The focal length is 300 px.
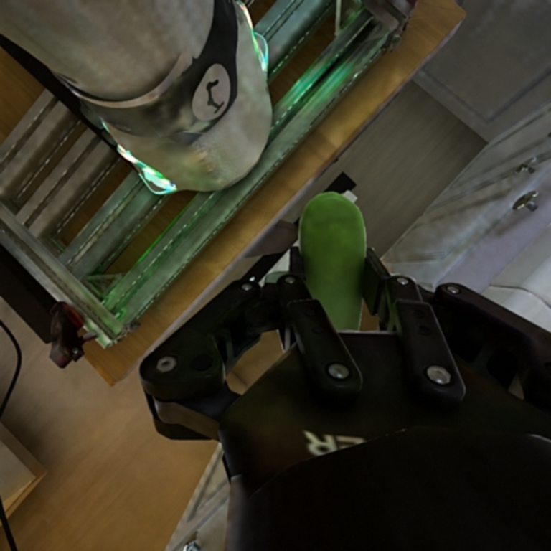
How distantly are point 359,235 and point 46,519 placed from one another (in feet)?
6.49

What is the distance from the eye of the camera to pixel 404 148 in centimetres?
116.0

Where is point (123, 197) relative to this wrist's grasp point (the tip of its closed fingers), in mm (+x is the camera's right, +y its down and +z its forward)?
(-204, -81, 172)

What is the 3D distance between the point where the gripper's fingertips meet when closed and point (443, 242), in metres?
0.52

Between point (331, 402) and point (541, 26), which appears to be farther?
point (541, 26)

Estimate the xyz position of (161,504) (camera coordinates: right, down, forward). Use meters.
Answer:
(-0.492, 0.989, 1.302)

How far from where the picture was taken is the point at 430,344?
0.286ft

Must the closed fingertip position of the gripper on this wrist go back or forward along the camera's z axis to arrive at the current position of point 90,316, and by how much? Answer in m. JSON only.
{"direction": "forward", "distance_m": 0.184}

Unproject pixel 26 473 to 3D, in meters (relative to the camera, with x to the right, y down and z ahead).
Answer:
(-1.019, 0.814, 1.234)

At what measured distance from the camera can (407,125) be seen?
115.7 centimetres

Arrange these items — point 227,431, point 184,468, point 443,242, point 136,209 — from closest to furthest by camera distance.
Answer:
point 227,431 < point 136,209 < point 443,242 < point 184,468

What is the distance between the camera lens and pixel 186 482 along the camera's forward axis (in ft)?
4.22

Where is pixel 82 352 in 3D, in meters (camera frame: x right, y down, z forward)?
(-0.200, 0.080, 0.312)

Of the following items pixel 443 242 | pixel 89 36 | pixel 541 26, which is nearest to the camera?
pixel 89 36

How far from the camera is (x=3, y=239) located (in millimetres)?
362

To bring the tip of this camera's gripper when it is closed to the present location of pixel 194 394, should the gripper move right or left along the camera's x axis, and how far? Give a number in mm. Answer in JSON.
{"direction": "left", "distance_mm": 53}

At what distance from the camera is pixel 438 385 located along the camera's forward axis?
0.240 ft

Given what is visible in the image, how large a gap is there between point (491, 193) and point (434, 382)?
2.179ft

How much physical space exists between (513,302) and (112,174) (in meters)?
0.46

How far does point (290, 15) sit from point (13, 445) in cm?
187.8

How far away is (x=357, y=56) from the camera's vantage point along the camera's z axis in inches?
12.28

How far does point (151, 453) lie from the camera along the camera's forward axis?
4.274ft

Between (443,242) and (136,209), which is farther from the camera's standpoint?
(443,242)

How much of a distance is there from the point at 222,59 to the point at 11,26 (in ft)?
0.36

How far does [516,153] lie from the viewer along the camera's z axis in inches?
25.87

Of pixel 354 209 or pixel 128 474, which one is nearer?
pixel 354 209

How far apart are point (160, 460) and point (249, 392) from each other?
1.52 meters
